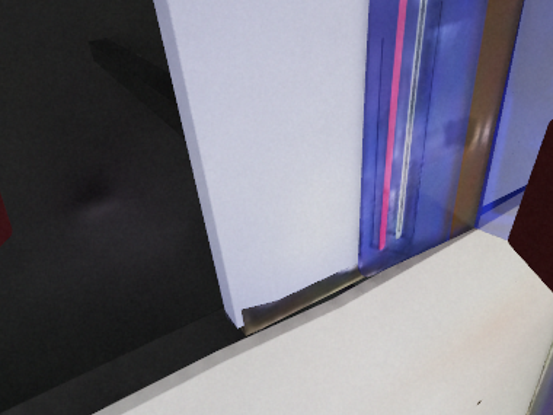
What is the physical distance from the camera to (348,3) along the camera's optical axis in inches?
9.80

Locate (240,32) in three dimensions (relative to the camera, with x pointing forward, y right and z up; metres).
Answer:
(0.222, -0.019, 0.092)

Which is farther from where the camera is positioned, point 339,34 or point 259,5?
point 339,34

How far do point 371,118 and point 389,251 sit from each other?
130mm

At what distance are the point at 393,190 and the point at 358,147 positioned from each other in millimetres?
56

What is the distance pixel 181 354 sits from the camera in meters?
1.078

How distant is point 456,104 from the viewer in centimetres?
33.2

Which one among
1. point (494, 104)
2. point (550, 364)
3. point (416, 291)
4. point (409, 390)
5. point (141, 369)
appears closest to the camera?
point (494, 104)

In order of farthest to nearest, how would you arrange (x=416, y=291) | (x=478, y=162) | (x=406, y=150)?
(x=416, y=291), (x=478, y=162), (x=406, y=150)

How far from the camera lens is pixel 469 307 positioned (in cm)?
51.2

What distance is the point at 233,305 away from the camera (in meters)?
0.307

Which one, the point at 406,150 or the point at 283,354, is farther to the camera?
the point at 283,354

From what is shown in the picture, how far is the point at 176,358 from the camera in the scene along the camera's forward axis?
106.8 cm

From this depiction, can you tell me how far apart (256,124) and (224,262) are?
0.096 meters

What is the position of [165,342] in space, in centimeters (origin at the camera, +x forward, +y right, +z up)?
(111.4, -30.1, -36.5)

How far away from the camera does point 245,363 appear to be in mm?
342

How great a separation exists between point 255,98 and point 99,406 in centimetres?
98.9

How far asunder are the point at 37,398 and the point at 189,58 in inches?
43.42

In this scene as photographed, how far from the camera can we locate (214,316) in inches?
46.45

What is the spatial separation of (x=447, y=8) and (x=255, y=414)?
0.358 metres

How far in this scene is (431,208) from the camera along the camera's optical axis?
1.236 ft

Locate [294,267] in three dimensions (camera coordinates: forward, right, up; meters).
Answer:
(0.323, 0.014, -0.046)

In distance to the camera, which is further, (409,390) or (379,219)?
(409,390)
